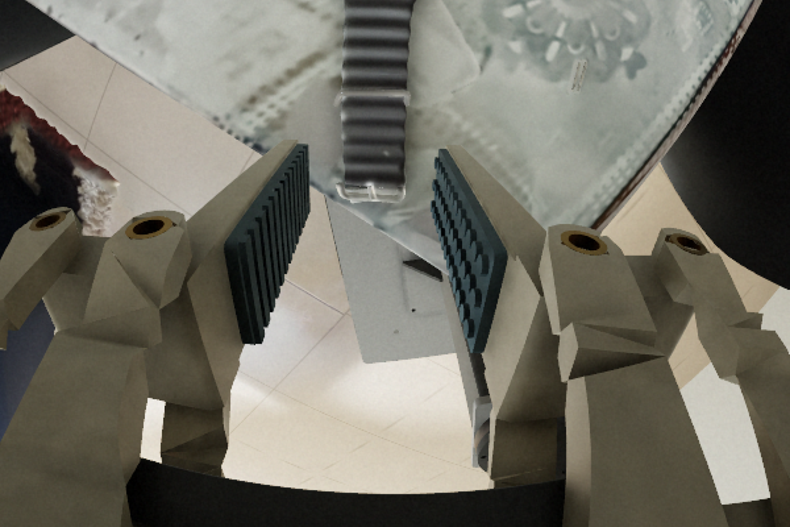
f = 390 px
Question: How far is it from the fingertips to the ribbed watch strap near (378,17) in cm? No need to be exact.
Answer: 6 cm.

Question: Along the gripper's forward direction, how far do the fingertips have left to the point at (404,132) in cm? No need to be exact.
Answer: 4 cm.

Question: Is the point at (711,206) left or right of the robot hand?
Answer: Right.

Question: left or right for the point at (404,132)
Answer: Right.

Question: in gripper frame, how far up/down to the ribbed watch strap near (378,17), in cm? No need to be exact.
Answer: Up by 4 cm.

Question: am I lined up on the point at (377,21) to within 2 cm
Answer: No.

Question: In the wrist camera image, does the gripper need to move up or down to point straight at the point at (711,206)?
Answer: Down.

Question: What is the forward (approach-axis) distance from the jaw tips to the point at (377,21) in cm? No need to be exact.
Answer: 4 cm.

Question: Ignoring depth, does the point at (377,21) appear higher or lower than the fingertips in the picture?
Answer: Higher.

